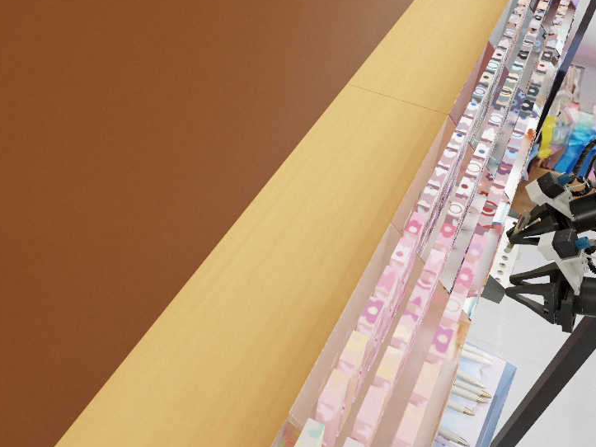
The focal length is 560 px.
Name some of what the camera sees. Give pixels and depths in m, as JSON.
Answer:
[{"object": "small carton", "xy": [449, 175], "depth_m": 0.638}]

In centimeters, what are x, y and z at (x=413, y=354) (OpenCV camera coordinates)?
(12.3, 13.9, 59.5)

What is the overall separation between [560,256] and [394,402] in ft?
1.24

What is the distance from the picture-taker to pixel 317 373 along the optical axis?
491 mm

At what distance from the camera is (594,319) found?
1155 mm

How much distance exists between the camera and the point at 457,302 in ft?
1.56

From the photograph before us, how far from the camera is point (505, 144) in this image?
0.85m

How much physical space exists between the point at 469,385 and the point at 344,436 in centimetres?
28.4

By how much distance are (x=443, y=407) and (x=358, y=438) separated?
16.1cm

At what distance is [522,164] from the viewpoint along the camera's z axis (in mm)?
821

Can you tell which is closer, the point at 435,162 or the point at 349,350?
the point at 349,350

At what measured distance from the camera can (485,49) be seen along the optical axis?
86.6 centimetres

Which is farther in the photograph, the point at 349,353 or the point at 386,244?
the point at 386,244

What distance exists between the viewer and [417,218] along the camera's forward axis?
54.2 cm

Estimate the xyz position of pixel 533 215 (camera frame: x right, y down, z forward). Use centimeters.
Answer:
(39.8, -1.3, 94.8)

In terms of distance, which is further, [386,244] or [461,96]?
[461,96]

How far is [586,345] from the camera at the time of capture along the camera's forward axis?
3.991 ft

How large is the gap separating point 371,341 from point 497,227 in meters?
0.33
